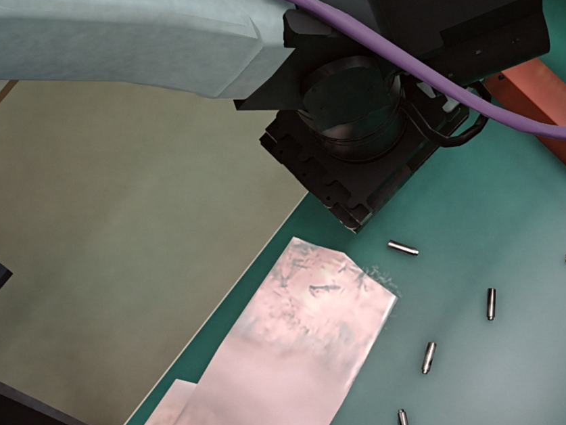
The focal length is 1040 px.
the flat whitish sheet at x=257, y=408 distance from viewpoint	686 millimeters
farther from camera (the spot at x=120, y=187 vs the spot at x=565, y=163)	The spot at x=120, y=187
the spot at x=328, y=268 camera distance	713 millimeters
